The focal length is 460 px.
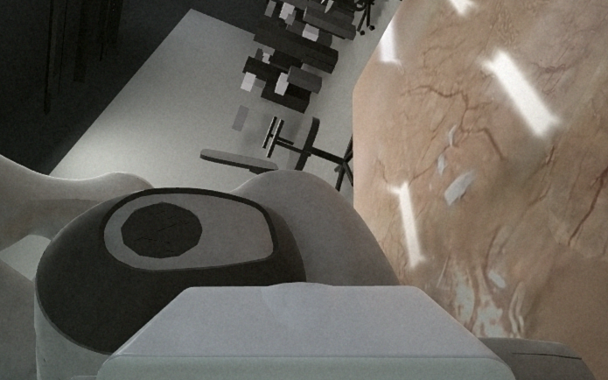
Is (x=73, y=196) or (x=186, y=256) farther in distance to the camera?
(x=73, y=196)

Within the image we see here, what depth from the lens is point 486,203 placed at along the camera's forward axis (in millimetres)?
420

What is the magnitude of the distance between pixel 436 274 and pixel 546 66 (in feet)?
0.700

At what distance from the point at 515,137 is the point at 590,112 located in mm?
77

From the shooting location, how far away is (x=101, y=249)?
0.171 metres

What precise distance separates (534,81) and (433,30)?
0.317m

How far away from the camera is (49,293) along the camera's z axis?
169 mm

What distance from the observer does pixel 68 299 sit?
0.540 ft

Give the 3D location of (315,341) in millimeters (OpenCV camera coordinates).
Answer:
(1, 21, 65)

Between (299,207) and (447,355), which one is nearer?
(447,355)

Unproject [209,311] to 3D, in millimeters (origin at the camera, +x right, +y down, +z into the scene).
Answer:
(-16, 20, 78)

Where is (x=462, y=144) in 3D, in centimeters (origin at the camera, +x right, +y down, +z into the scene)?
(16.8, -5.0, 49.7)

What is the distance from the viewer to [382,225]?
0.626 meters

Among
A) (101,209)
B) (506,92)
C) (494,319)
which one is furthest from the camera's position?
(506,92)

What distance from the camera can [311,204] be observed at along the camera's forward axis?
0.812 ft

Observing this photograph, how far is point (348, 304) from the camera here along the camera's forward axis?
3.23 inches

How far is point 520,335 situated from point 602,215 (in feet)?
0.322

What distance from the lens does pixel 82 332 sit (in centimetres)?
16.1

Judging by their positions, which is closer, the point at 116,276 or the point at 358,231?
the point at 116,276

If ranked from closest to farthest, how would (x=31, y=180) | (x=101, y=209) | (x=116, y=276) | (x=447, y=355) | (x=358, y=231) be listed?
(x=447, y=355) → (x=116, y=276) → (x=101, y=209) → (x=358, y=231) → (x=31, y=180)

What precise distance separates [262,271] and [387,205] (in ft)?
1.539

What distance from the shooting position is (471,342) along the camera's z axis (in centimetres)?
6.5

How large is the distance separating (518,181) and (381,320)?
14.04 inches
